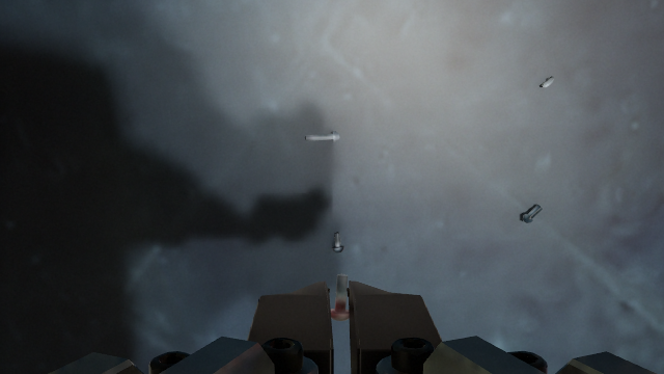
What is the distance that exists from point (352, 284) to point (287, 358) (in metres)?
0.061

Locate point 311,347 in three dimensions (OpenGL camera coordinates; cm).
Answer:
(-0.3, -2.3, -8.5)

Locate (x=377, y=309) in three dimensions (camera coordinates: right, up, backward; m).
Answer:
(0.008, -0.020, -0.102)

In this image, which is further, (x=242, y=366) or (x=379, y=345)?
(x=379, y=345)

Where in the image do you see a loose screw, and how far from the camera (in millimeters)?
(341,295), 142 millimeters

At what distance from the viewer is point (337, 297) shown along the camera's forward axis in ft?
0.466

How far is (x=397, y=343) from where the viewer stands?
0.250ft

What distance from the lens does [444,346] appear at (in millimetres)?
65

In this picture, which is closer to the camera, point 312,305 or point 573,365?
point 573,365

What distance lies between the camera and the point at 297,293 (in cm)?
11.4

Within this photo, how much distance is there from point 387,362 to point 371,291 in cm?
4.0

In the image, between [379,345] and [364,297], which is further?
[364,297]

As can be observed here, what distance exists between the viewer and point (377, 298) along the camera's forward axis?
0.108 m

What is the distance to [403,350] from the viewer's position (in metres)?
0.074

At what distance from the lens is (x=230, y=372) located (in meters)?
0.060

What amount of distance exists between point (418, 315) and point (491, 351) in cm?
3.6

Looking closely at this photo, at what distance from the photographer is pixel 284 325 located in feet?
0.309
